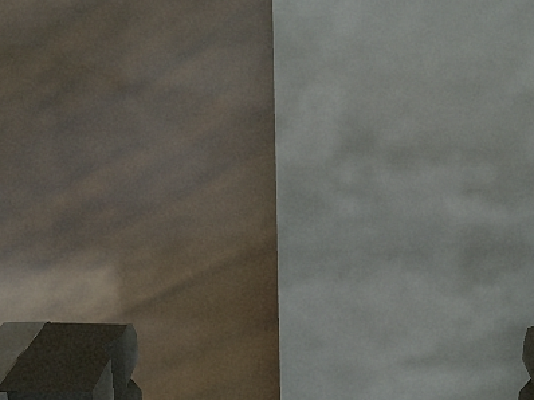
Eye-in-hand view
The surface at (113, 59): how far above or below the gripper axis, as the wrist camera sees it (centimetres)? Roughly is fine. Say it as you would aloud.
Answer:
up four centimetres
For the fingers to point straight at the surface at (303, 93), how much horizontal and vertical travel is needed (centimetres)? Roughly is fine. Say it as you would aloud.
Answer:
left zero centimetres, then up three centimetres
Find the depth of the surface at (303, 93). In centimetres, please. Roughly is fine. Say it as you would aloud.
Answer:
ten centimetres
